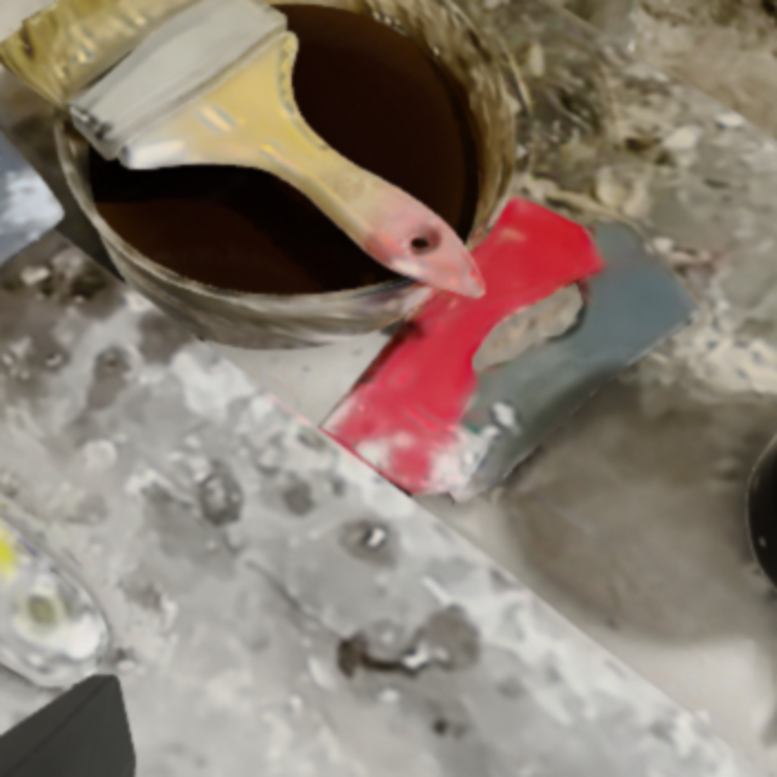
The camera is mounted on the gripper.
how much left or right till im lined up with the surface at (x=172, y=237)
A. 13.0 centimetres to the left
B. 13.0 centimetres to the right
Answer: A.
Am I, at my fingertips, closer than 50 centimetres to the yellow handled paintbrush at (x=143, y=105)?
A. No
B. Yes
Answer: B.
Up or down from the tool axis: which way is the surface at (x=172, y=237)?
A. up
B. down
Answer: B.
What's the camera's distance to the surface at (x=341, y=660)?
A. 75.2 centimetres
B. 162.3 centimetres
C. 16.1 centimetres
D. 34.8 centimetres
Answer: D.
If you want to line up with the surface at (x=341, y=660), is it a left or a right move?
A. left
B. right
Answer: A.
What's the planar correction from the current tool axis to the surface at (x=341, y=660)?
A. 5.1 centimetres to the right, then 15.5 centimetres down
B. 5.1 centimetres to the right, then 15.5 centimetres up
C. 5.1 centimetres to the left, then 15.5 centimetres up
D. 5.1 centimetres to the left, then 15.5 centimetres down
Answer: D.
